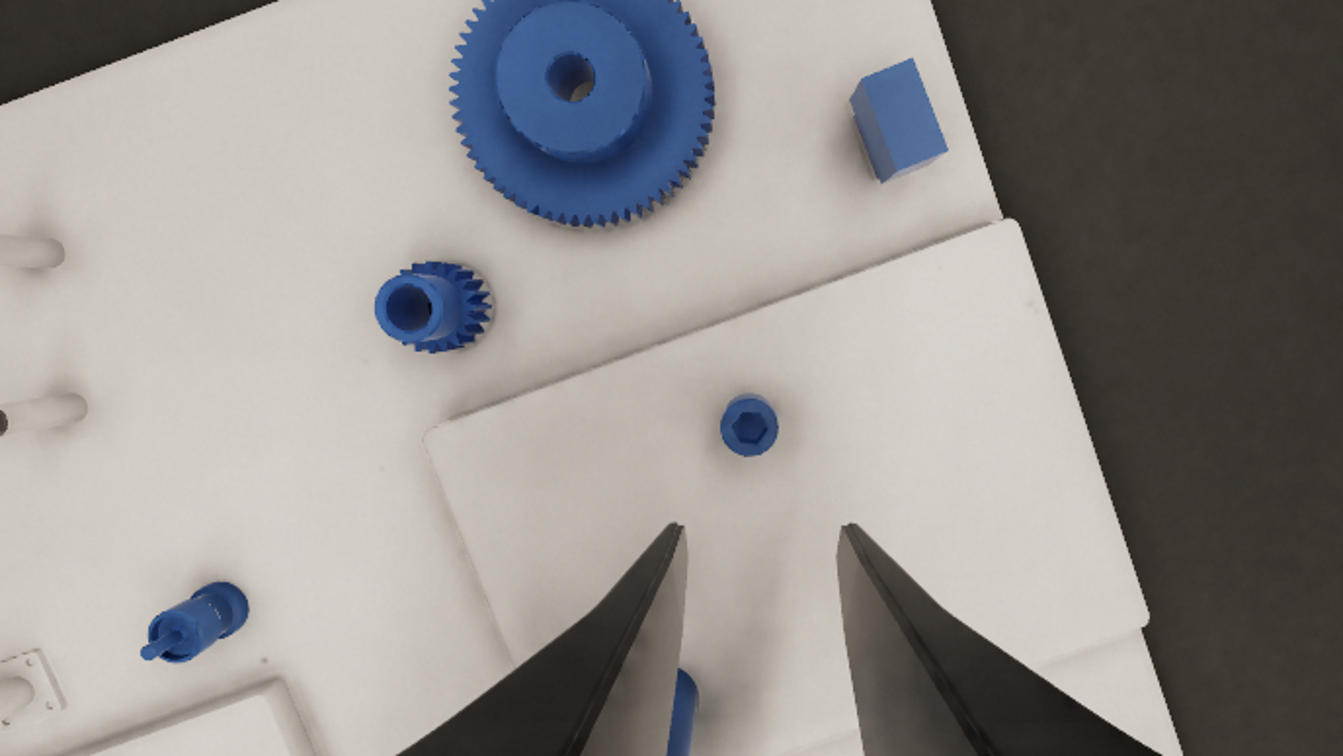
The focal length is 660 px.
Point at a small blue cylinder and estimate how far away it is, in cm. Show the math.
Position in the image: (746, 419)
Endpoints: (749, 392), (749, 457)
Span in the image = 457 − 392 = 65 px
Real span ≈ 1.4 cm
Distance from the camera = focal length × real span ÷ span in the image = 660 × 1.4 ÷ 65 = 14.2 cm
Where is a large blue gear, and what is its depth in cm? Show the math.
Position in the image: (520, 59)
Endpoints: (455, 72), (714, 109)
Span in the image = √((714 − 455)² + (109 − 72)²) = 262 px
Real span ≈ 6.2 cm
Distance from the camera = focal length × real span ÷ span in the image = 660 × 6.2 ÷ 262 = 15.6 cm
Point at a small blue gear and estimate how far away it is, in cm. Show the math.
Position in the image: (405, 309)
Endpoints: (433, 262), (433, 353)
Span in the image = 353 − 262 = 91 px
Real span ≈ 2.2 cm
Distance from the camera = focal length × real span ÷ span in the image = 660 × 2.2 ÷ 91 = 16.0 cm
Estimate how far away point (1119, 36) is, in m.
0.17
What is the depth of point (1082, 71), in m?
0.17
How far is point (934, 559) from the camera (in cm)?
16.1
